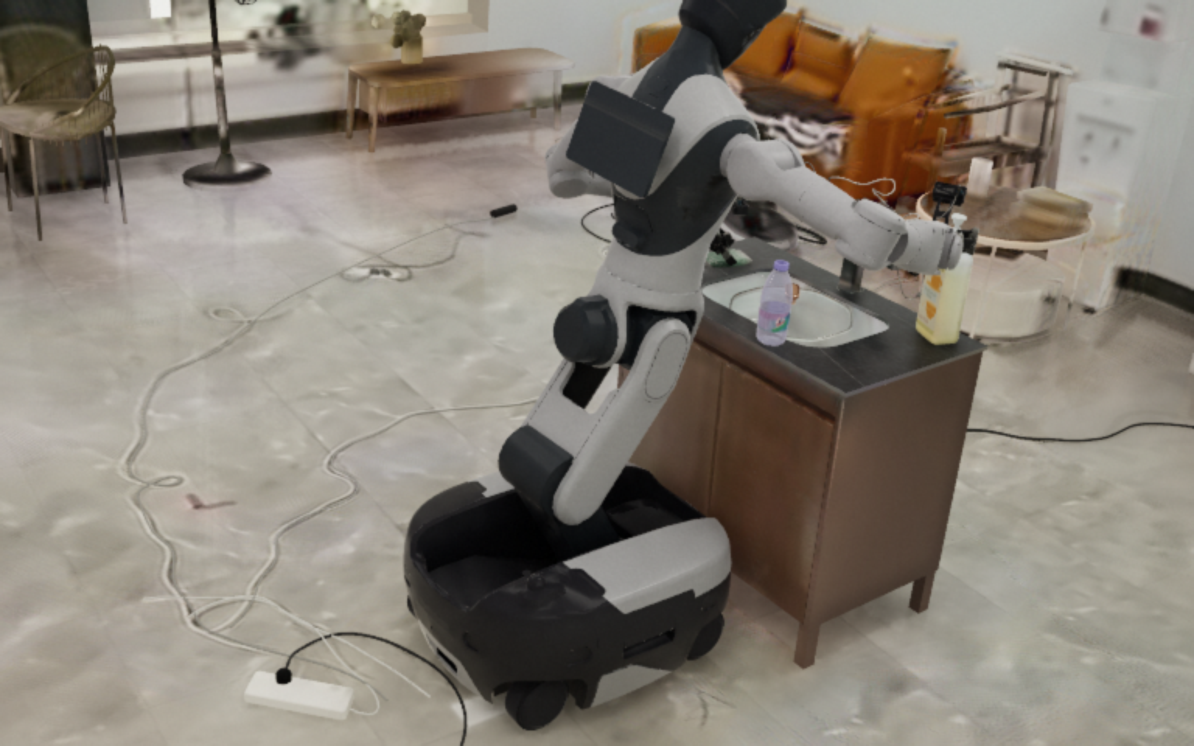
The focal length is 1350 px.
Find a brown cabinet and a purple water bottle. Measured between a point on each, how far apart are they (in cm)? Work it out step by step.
Brown cabinet: pixel (771, 521), depth ≈ 321.3 cm
Purple water bottle: pixel (779, 282), depth ≈ 303.9 cm
Difference across the image ≈ 55.7 cm
Depth difference = 321.3 − 303.9 = 17.4 cm
Distance = √(difference across the image² + depth difference²) = √(55.7² + 17.4²) = 58.4 cm
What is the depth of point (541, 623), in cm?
284.9
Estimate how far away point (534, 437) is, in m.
3.031
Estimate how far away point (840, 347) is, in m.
3.124
